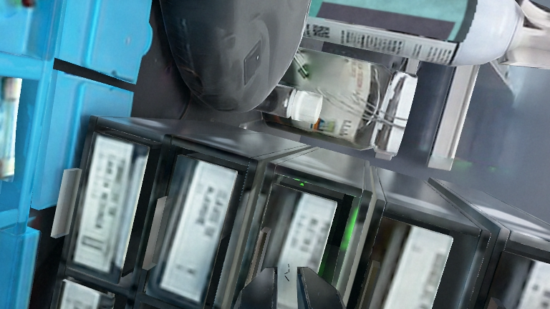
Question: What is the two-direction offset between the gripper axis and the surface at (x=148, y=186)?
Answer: 5.9 cm to the left / 1.0 cm down

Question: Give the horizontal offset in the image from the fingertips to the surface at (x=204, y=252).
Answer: 2.5 cm to the left

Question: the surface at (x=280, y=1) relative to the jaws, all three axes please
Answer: 0.1 cm to the left / 5.8 cm up / 14.7 cm forward

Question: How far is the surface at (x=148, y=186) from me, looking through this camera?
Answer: about 19.0 cm

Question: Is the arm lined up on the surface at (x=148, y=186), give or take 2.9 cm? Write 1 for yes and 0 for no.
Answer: 0

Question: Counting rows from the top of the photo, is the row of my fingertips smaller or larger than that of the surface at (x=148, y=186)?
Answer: larger

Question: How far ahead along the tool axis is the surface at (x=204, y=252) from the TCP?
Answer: about 1.1 cm

